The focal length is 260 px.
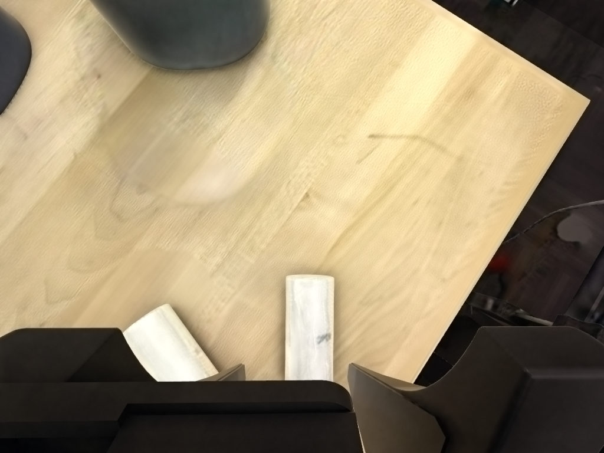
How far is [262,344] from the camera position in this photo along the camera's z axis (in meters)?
0.197

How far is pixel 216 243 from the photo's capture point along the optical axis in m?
0.205

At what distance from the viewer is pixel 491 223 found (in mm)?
210

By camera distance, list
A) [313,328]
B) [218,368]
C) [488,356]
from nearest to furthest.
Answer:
[488,356] < [313,328] < [218,368]

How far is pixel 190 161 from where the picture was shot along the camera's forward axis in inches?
8.39

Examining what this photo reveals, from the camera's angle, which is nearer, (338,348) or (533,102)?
(338,348)

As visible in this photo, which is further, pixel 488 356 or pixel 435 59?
pixel 435 59

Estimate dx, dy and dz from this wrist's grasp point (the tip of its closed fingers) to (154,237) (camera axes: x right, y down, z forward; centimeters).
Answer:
(-11.3, -7.1, 6.0)

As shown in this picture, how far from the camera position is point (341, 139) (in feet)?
0.712

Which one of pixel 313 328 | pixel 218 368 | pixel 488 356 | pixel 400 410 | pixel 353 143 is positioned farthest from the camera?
pixel 353 143

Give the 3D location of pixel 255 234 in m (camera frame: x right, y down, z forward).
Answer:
(-0.037, 0.006, 0.207)

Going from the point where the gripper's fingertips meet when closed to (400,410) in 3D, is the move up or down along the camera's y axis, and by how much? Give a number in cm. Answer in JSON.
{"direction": "up", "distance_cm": 2.4}

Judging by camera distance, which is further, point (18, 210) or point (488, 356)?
point (18, 210)

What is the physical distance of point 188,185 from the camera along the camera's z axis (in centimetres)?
21.1

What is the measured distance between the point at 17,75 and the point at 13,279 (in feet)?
0.542

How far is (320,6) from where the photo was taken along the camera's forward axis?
23.1 cm

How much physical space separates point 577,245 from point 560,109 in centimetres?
126.7

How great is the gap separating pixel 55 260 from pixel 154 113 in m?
0.139

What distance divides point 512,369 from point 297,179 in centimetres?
18.5

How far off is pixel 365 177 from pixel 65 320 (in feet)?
0.841

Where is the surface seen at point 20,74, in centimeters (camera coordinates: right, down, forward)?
(-23.3, -12.6, 21.6)

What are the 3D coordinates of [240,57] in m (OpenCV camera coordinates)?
(-0.052, -0.141, 0.219)

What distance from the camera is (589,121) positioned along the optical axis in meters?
1.144

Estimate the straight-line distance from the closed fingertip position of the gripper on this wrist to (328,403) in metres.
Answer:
0.125

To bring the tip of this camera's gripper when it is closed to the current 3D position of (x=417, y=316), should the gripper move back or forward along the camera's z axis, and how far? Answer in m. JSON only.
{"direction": "forward", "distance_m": 0.056}

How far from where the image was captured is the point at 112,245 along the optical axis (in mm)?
204

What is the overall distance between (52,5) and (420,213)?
14.30 inches
